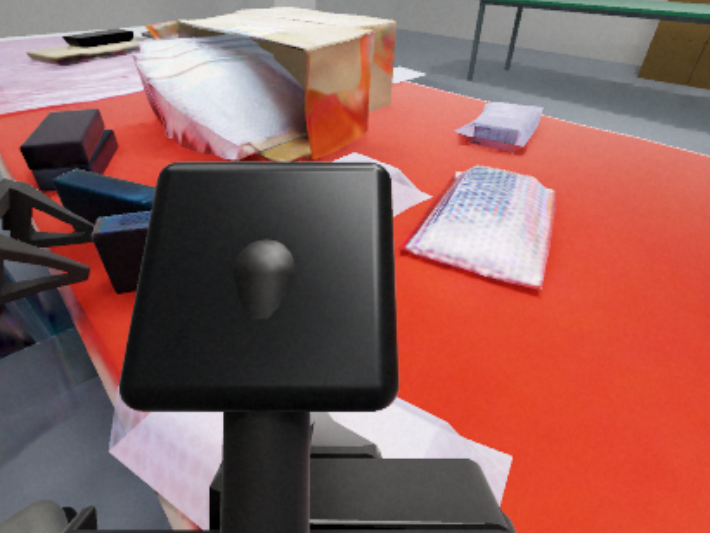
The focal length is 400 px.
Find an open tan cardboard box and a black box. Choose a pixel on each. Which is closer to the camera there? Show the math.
Open tan cardboard box: at (347, 66), depth ≈ 66.7 cm
Black box: at (61, 130), depth ≈ 57.3 cm
Comparison: 57.3 < 66.7
Closer to the camera: black box
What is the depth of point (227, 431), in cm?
6.1
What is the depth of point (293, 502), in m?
0.06
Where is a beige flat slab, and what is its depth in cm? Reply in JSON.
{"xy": [116, 51], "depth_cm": 129.1}
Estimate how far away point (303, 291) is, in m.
0.06
